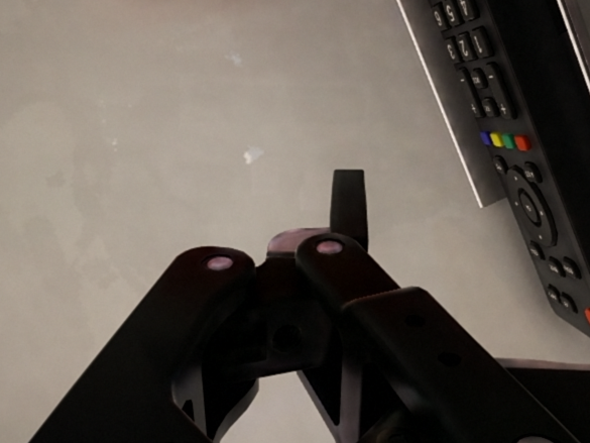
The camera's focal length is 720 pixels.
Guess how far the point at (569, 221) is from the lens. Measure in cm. 20.3 centimeters.
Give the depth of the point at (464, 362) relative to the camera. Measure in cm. 8.9 centimeters.
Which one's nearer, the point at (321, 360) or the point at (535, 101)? The point at (321, 360).
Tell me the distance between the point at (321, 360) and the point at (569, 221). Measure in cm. 10.8 centimeters.
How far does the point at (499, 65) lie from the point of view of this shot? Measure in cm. 20.1 centimeters.
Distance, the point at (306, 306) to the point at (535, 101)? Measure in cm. 11.0 centimeters.
